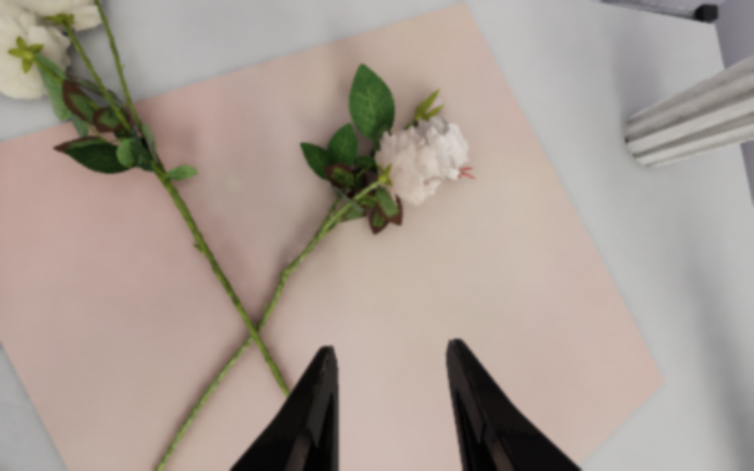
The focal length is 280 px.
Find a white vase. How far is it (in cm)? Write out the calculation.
Location: (664, 125)
Opposite edges: (684, 89), (714, 150)
Apparent size = √((714 − 684)² + (150 − 89)²) = 68 px
Real size ≈ 7.6 cm
Distance = focal length × real size / apparent size = 280 × 7.6 / 68 = 31.3 cm
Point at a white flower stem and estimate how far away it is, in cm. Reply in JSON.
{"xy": [37, 37], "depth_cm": 20.8}
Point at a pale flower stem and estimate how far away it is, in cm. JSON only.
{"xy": [439, 146], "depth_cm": 25.1}
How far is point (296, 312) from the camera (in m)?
0.26
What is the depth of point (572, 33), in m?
0.38
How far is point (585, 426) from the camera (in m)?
0.31
